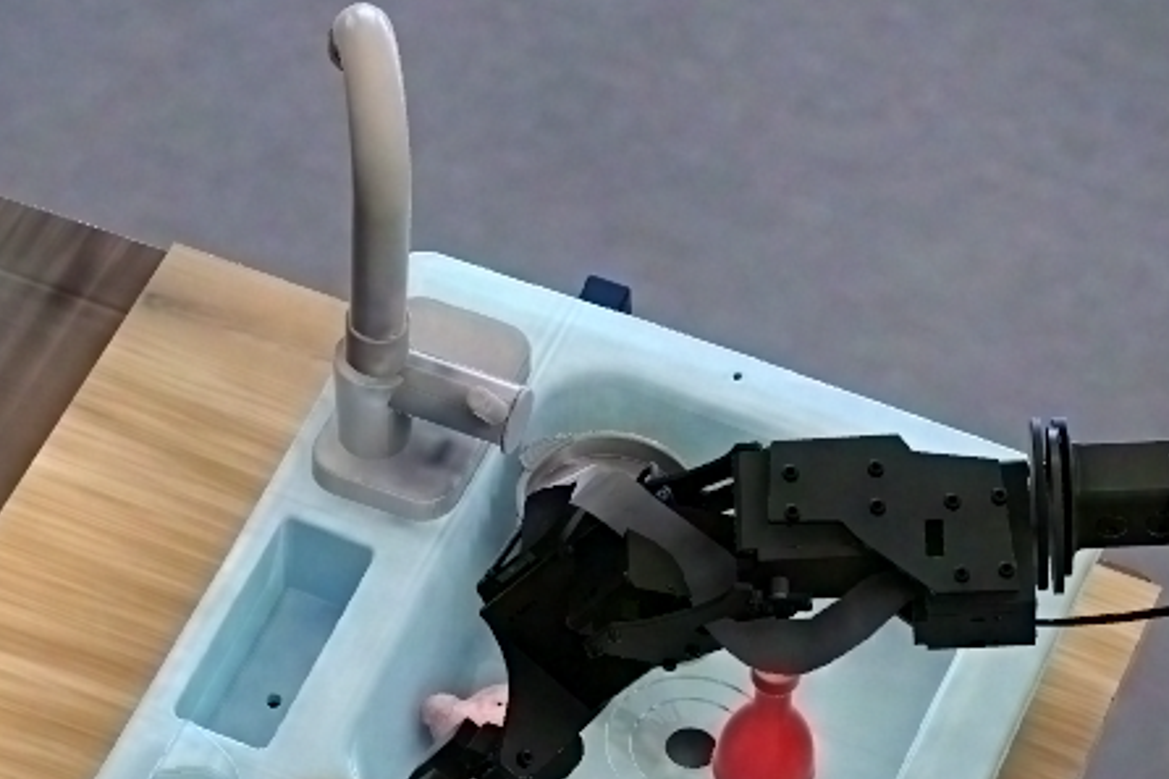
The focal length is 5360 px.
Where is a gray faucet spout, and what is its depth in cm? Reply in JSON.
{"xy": [389, 135], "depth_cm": 172.4}
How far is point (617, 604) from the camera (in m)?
1.522
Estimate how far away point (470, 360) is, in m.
1.852
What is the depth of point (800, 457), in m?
1.499
